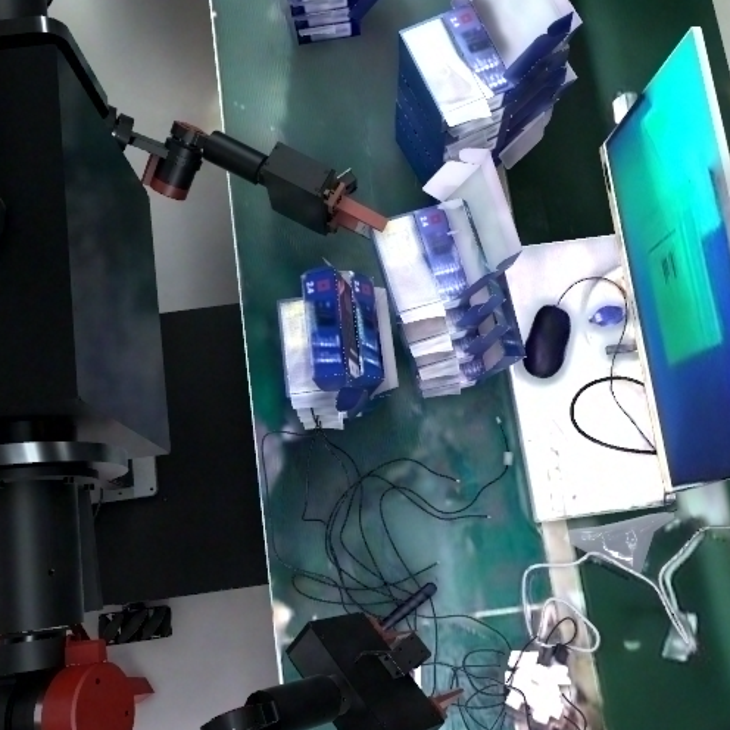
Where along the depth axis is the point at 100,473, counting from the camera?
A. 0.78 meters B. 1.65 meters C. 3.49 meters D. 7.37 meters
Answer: A
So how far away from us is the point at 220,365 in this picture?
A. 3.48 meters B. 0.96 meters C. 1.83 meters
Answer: C
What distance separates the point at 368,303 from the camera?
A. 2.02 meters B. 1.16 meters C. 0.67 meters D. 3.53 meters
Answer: B
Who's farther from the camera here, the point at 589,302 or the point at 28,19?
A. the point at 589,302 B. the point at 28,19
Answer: A
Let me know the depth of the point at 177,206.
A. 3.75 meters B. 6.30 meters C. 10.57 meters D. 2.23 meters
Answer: D
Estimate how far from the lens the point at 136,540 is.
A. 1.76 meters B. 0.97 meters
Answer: A
